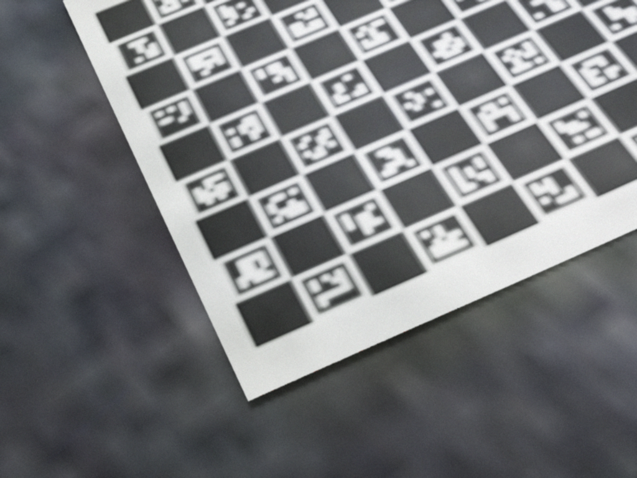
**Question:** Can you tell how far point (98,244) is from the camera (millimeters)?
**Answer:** 464 millimetres

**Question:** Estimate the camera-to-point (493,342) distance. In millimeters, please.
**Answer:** 413 millimetres

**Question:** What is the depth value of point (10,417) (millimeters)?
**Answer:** 426 millimetres

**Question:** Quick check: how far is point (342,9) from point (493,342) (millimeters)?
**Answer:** 160 millimetres

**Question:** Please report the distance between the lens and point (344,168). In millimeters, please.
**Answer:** 463 millimetres

